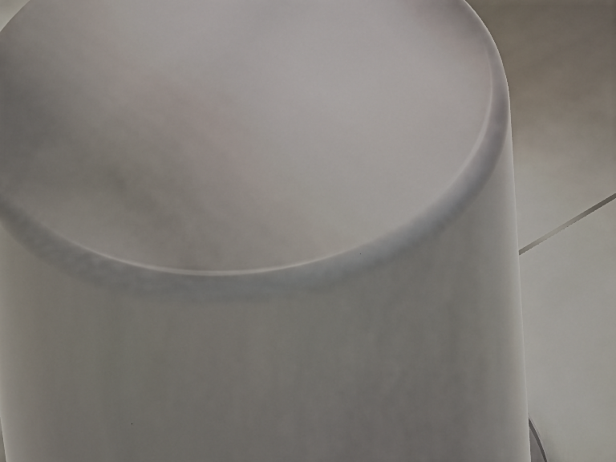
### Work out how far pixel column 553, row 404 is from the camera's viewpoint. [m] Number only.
0.972

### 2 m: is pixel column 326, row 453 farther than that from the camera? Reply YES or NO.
NO.

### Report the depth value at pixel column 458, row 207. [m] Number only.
0.727

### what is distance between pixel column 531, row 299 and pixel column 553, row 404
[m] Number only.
0.061

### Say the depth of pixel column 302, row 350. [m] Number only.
0.723

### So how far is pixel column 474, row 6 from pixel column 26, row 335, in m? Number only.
0.456

